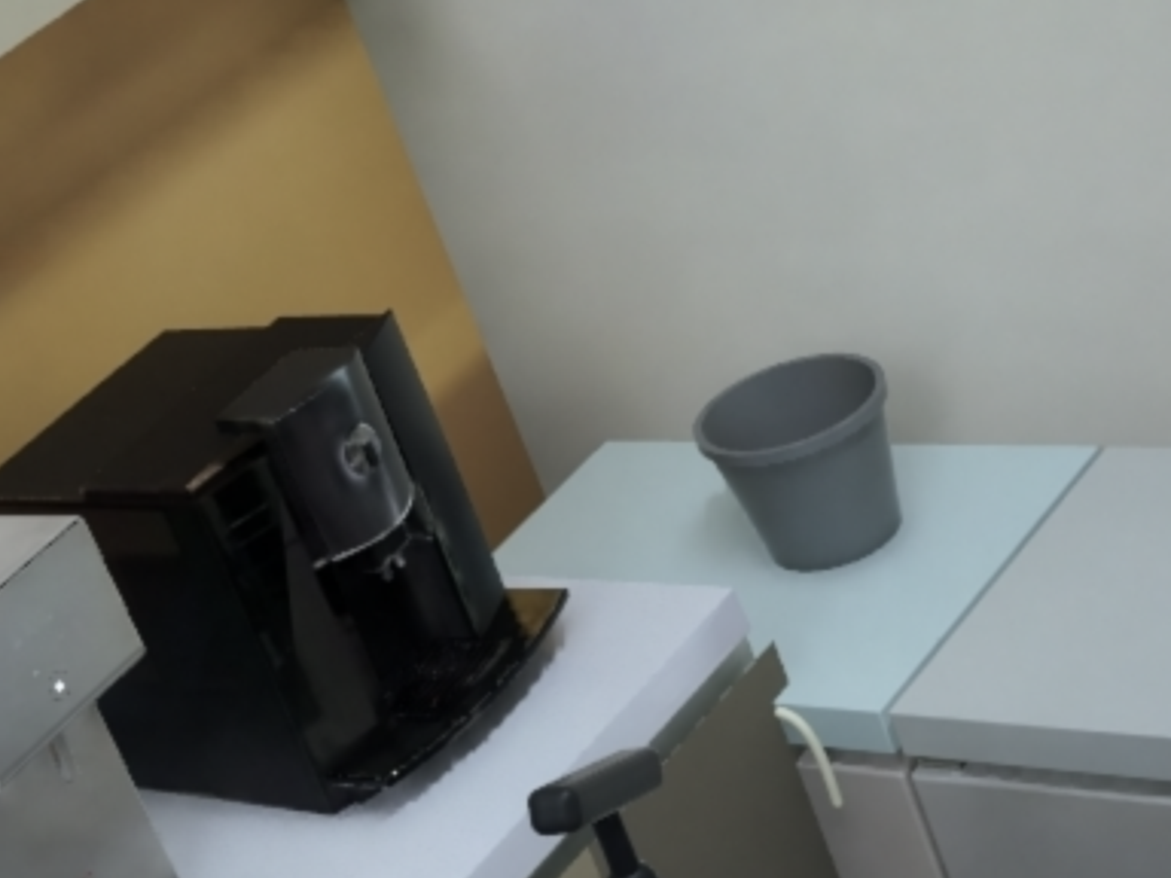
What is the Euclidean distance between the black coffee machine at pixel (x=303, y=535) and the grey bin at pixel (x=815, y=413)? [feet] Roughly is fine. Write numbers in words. two feet
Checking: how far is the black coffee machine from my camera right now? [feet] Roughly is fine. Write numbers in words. eight feet
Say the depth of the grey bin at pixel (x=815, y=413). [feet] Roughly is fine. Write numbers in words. ten feet
